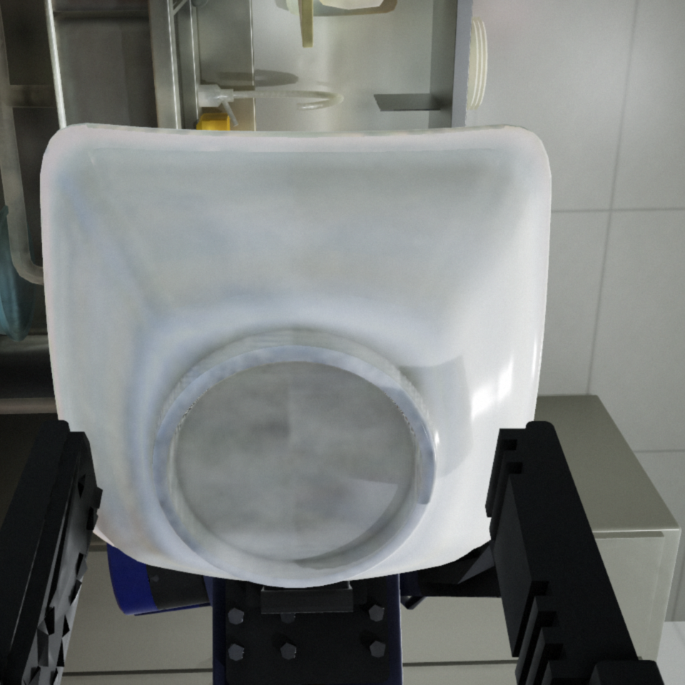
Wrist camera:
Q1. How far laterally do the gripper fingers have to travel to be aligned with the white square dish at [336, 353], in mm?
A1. 5 mm to the right

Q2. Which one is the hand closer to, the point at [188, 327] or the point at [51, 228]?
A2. the point at [188, 327]

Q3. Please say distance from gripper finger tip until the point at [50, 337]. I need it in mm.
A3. 52 mm

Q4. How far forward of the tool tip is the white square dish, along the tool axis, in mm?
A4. 5 mm

